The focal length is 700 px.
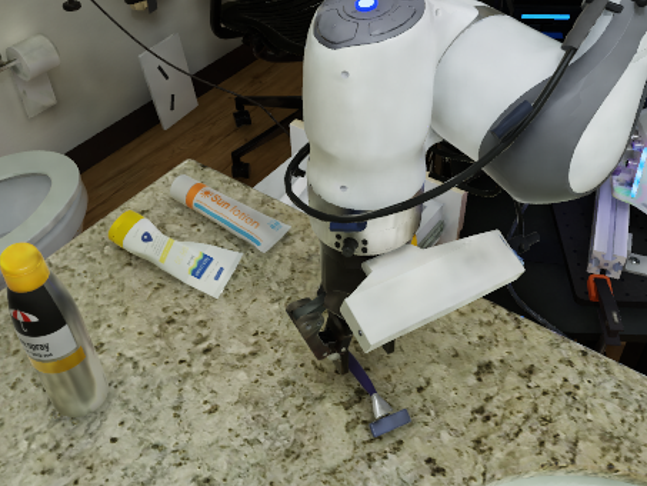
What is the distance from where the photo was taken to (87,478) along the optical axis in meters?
0.629

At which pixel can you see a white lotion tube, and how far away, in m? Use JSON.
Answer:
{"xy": [220, 263], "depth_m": 0.792}

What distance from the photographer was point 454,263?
50.1 cm

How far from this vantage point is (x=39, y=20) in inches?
76.32

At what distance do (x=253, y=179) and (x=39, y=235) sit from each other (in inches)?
34.65

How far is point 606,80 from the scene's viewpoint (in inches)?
15.91

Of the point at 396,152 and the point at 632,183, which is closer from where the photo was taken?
the point at 396,152

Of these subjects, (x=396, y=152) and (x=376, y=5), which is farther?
(x=396, y=152)

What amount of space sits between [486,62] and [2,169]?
4.814 ft

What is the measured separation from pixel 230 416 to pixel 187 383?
0.059 meters

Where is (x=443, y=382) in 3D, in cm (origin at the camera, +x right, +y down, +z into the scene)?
(11.7, 13.5, 69.0)

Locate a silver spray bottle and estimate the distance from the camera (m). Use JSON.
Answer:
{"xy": [33, 320], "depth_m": 0.575}

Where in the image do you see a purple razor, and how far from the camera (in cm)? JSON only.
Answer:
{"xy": [402, 420], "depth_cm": 65.3}

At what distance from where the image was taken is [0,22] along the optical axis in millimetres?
1847

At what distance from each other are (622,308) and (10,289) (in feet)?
2.352

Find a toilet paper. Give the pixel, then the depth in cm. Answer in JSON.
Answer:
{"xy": [29, 55], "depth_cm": 184.3}

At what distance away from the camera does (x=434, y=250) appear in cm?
50.9

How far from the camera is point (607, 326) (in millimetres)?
844

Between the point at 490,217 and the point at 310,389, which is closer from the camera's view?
the point at 310,389

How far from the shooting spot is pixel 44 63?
1.881 metres

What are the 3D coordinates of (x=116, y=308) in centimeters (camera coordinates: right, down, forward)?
(-22.6, 7.1, 76.9)
